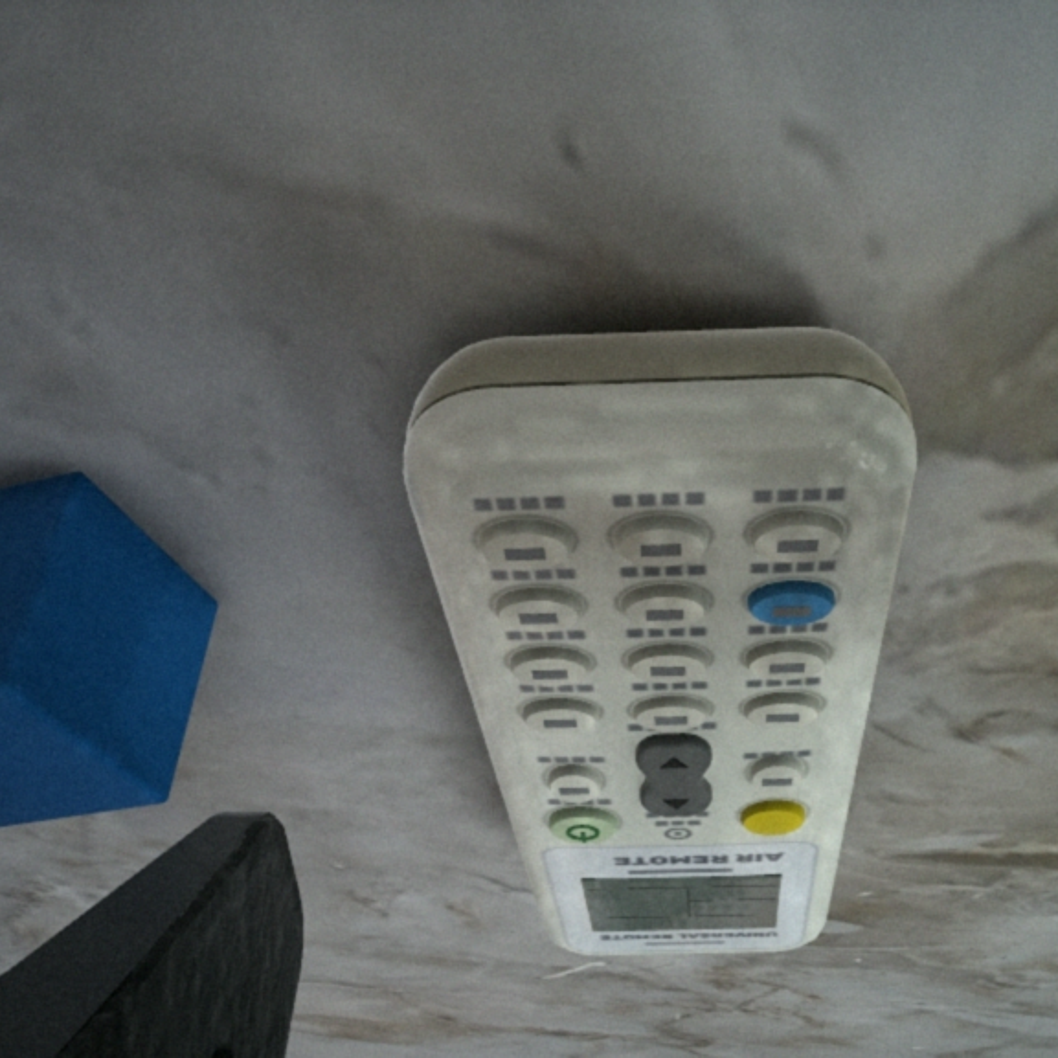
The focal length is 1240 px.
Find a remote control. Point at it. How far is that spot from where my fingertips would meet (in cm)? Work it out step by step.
Where the fingertips would meet: pixel (706, 863), depth ≈ 11.0 cm
Remote control: pixel (739, 555), depth ≈ 11.7 cm
Forward = object depth − fingertip depth = 11.7 − 11.0 = 0.7 cm
Right of the fingertips ≈ 0.3 cm
Down from the fingertips ≈ -2.7 cm
Total distance = √(forward² + right² + down²) = √(0.7² + 0.3² + (-2.7)²) = 2.8 cm
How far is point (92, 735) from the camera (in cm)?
13.9
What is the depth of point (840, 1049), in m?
0.341
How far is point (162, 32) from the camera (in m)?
0.101
